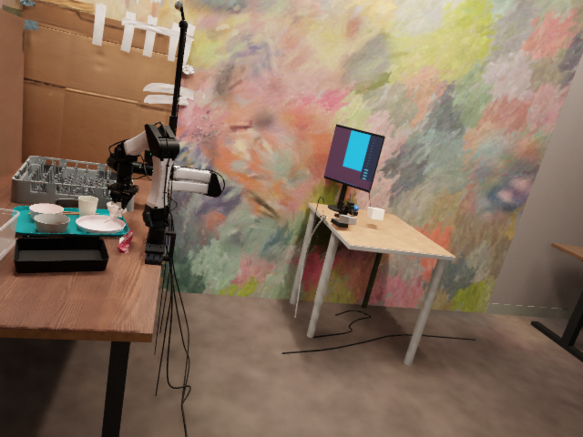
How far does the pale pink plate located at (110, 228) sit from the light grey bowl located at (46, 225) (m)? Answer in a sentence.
Measured point to point, the light grey bowl located at (46, 225) and the pale pink plate located at (110, 228) are 0.25m apart.
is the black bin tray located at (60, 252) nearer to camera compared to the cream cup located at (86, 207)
yes
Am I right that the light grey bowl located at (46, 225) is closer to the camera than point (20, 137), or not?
yes
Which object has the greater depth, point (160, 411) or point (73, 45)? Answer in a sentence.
As for point (160, 411) and point (73, 45), the farther away is point (73, 45).
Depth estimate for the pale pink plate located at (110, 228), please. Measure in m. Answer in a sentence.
The distance from the camera to the pale pink plate located at (110, 228) comes out to 1.76m.
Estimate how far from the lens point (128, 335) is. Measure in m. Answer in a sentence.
Relative to the camera, point (128, 335) sits at a depth of 1.13m.
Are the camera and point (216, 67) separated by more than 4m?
no
